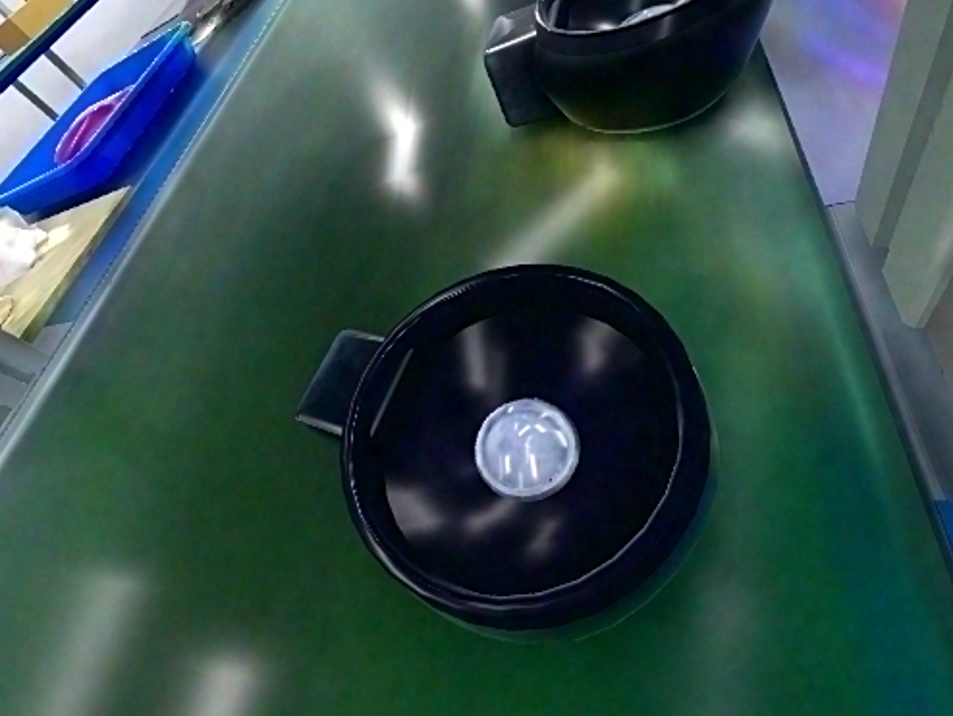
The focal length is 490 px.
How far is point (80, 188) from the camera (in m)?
0.492
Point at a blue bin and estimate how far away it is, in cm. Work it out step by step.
Location: (166, 62)
Edges: (23, 214), (188, 30)
Span in pixels = √((188 - 23)² + (214 - 30)²) = 247 px
Physical span ≈ 27.8 cm
Depth = focal length · physical span / span in pixels = 490 · 27.8 / 247 = 55.1 cm
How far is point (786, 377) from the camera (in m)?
0.124
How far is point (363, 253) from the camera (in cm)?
23.4
